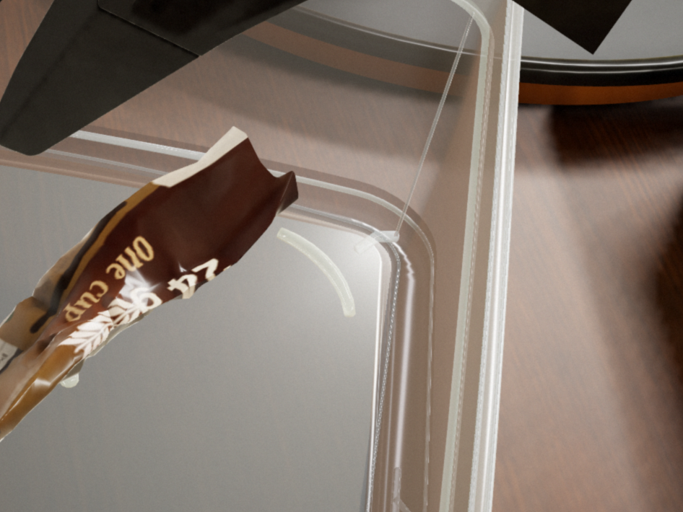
Operator: Give me the range from the camera to the spot at 539,482. Use centimeters. Round it. Format: JSON
Robot: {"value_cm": 48}
Operator: From where the camera stands, is the spot at 535,153 or the spot at 42,94 closer? Format: JSON
Robot: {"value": "spot at 42,94"}
Operator: What's the z-distance of the spot at 523,352 from the camera in centimeters? Round it. Format: JSON
Robot: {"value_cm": 51}
Operator: What's the spatial distance between the spot at 539,482 and the spot at 535,153 in centimeters? Round it. Format: JSON
Robot: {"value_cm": 14}
Operator: For this image, determine the depth of the spot at 541,184. Use centimeters. Round it. Format: JSON
Robot: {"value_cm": 57}
Operator: Is the spot at 520,94 less than 90cm out from the lens? Format: JSON
Robot: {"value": true}
Operator: How far from the camera would you say the spot at 559,156 is in centimeters? Round it. Format: JSON
Robot: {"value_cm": 58}
